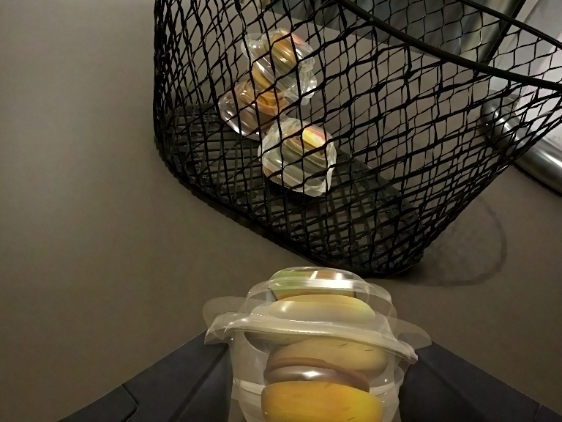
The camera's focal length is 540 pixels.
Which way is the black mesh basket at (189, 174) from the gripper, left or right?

That's left.

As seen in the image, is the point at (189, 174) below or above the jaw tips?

The point at (189, 174) appears above the jaw tips in the image.

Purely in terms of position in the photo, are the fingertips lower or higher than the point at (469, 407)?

In the photo, the fingertips appear higher than the point at (469, 407).

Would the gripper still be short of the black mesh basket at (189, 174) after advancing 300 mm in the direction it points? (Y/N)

N.

